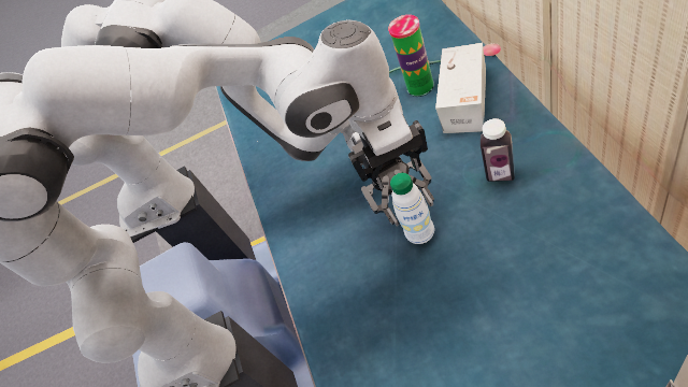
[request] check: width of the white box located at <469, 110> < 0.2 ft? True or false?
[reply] False
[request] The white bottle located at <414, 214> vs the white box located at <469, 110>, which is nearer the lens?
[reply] The white bottle
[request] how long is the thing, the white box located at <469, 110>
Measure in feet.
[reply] About 0.7 ft
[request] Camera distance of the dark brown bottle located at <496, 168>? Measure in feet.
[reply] About 3.8 ft
